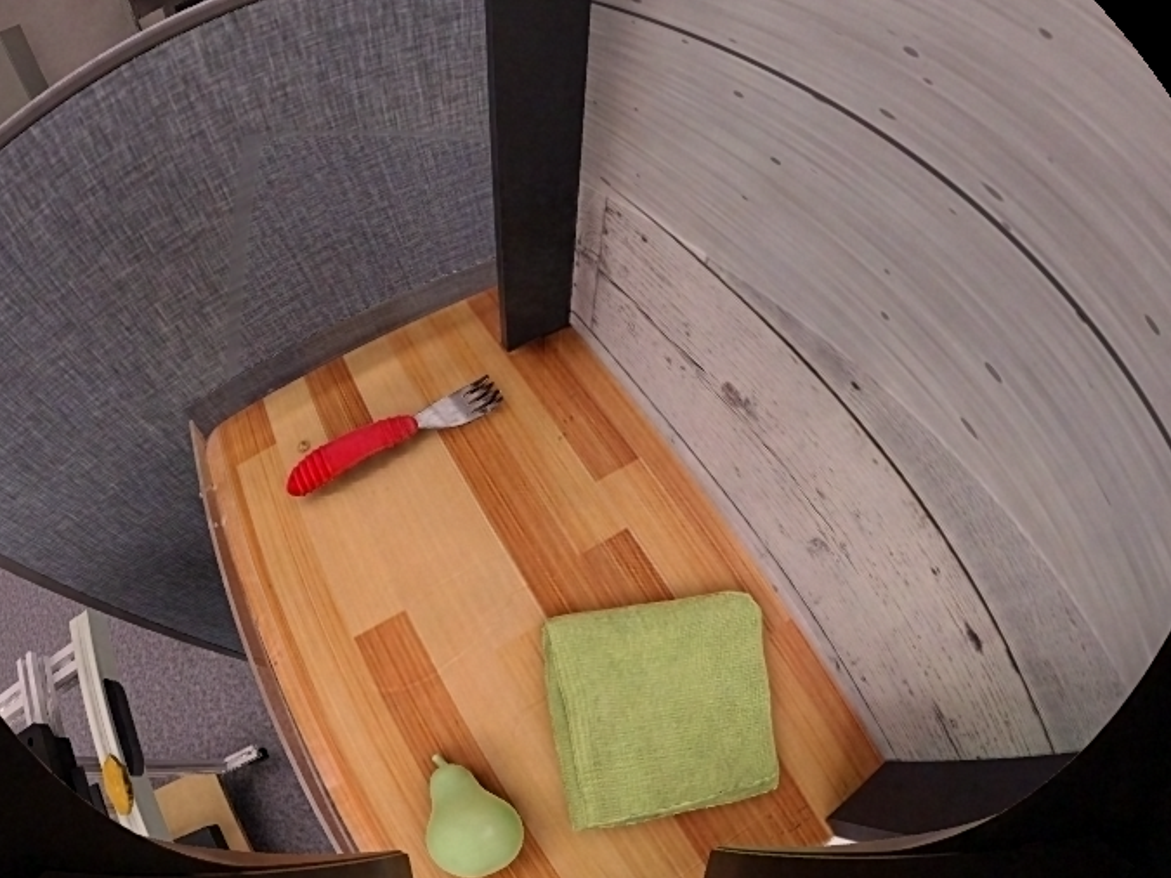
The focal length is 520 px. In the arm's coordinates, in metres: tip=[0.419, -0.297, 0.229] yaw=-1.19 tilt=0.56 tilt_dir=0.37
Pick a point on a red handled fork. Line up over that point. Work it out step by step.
Red handled fork: at (453, 415)
Going straight down, the gripper lands at: (549, 793)
Gap right in the picture ≈ -0.055 m
Gap up in the picture ≈ 0.202 m
Picture right, in the arm's axes = (cos(yaw), sin(yaw)) = (cos(-1.19), sin(-1.19)) = (0.372, -0.928)
Picture up, in the arm's axes = (-sin(yaw), cos(yaw)) = (0.928, 0.372)
Move = gap right * picture right + gap up * picture up = -0.055 * (0.372, -0.928) + 0.202 * (0.928, 0.372) = (0.167, 0.126) m
Goal = tip + move = (0.419, -0.297) + (0.167, 0.126) = (0.586, -0.171) m
Distance to move = sqrt(0.167^2 + 0.126^2) = 0.209 m
Lined up to begin with (within 0.02 m)? 0.209 >= 0.02, so no
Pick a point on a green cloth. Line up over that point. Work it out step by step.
Green cloth: at (658, 746)
Going straight down, the gripper lands at: (549, 793)
Gap right in the picture ≈ 0.050 m
Gap up in the picture ≈ 0.021 m
Picture right, in the arm's axes = (cos(yaw), sin(yaw)) = (cos(-1.19), sin(-1.19)) = (0.372, -0.928)
Picture up, in the arm's axes = (-sin(yaw), cos(yaw)) = (0.928, 0.372)
Move = gap right * picture right + gap up * picture up = 0.050 * (0.372, -0.928) + 0.021 * (0.928, 0.372) = (0.038, -0.039) m
Goal = tip + move = (0.419, -0.297) + (0.038, -0.039) = (0.457, -0.336) m
Distance to move = sqrt(0.038^2 + (-0.039)^2) = 0.054 m
Lined up to begin with (within 0.02 m)? 0.054 >= 0.02, so no
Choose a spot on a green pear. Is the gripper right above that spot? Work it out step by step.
Green pear: at (474, 828)
Going straight down, the gripper lands at: (549, 793)
Gap right in the picture ≈ -0.030 m
Gap up in the picture ≈ -0.010 m
Picture right, in the arm's axes = (cos(yaw), sin(yaw)) = (cos(-1.19), sin(-1.19)) = (0.372, -0.928)
Picture up, in the arm's axes = (-sin(yaw), cos(yaw)) = (0.928, 0.372)
Move = gap right * picture right + gap up * picture up = -0.030 * (0.372, -0.928) + (-0.010) * (0.928, 0.372) = (-0.020, 0.024) m
Goal = tip + move = (0.419, -0.297) + (-0.020, 0.024) = (0.399, -0.273) m
Distance to move = sqrt((-0.020)^2 + 0.024^2) = 0.031 m
Lined up (within 0.02 m)? 0.031 >= 0.02, so no
